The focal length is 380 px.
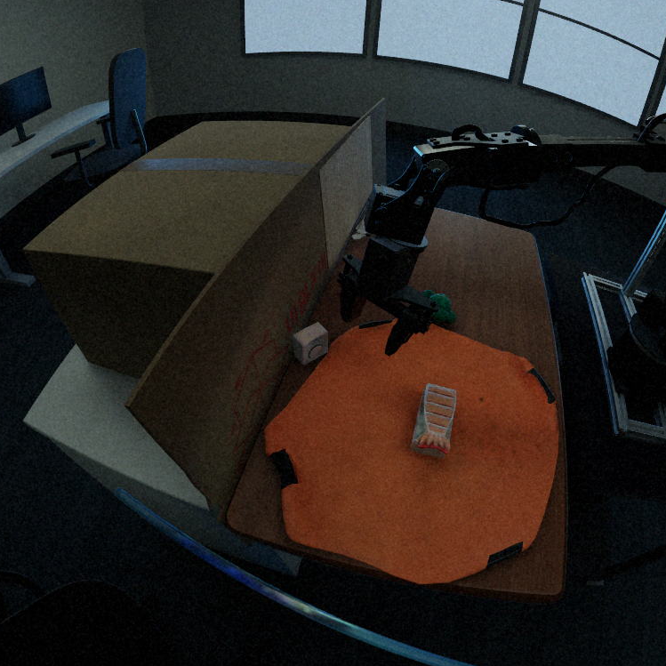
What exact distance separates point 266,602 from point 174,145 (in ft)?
3.632

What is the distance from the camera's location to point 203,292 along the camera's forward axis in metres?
0.272

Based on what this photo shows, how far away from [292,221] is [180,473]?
347 millimetres

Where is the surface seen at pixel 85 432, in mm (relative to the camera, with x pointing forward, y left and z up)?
(488, 384, -143)

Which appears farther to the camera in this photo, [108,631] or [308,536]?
[108,631]

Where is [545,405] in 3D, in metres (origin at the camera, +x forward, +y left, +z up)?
(0.395, -0.251, -0.083)

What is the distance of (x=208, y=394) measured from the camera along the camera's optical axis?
0.290 m

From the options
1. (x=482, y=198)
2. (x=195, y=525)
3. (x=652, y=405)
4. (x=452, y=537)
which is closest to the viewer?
(x=482, y=198)

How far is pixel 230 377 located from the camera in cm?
32.3

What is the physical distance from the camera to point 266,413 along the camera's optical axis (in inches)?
15.57

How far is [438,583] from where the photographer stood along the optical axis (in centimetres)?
27.2

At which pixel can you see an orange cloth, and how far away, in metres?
[349,405], 0.400 metres

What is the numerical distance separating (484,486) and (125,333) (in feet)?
1.564

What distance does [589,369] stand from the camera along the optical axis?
1.639ft

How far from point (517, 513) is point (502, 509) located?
0.056 feet

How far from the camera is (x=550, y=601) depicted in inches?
9.84

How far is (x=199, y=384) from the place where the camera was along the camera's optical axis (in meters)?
0.277

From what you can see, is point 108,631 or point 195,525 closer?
point 108,631
